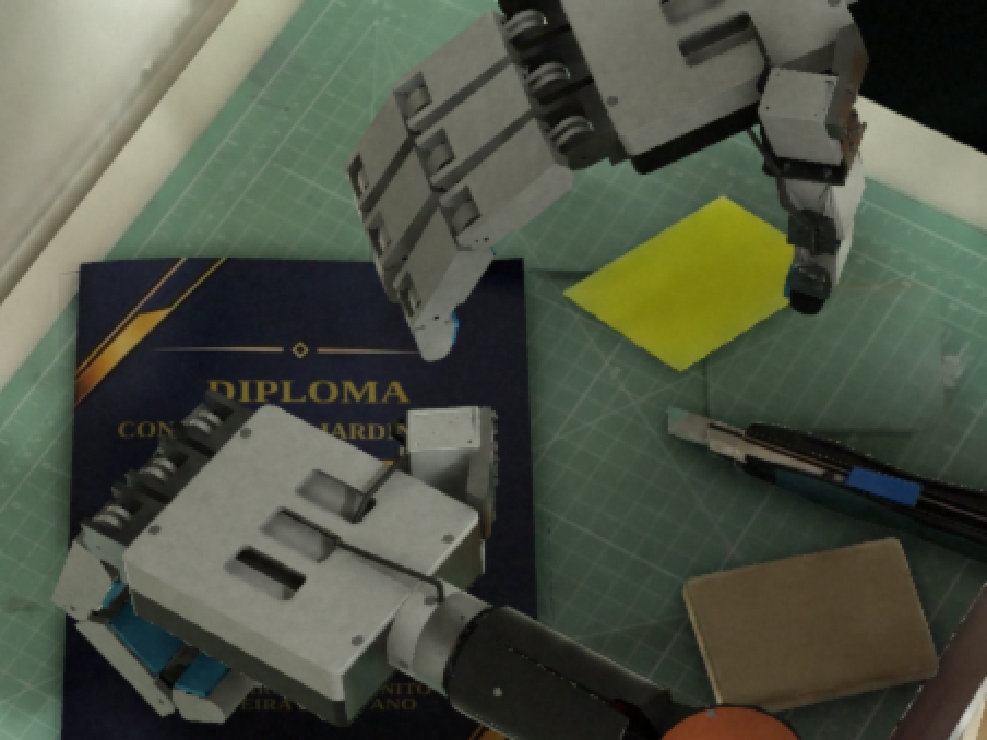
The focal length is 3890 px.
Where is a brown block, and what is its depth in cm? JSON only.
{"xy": [754, 612], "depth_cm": 180.8}
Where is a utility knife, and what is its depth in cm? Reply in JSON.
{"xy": [857, 481], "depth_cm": 183.6}
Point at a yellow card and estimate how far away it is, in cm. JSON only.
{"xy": [656, 300], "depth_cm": 191.1}
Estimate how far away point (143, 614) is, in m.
1.626
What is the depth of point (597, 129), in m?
1.707
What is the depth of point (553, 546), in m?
1.846
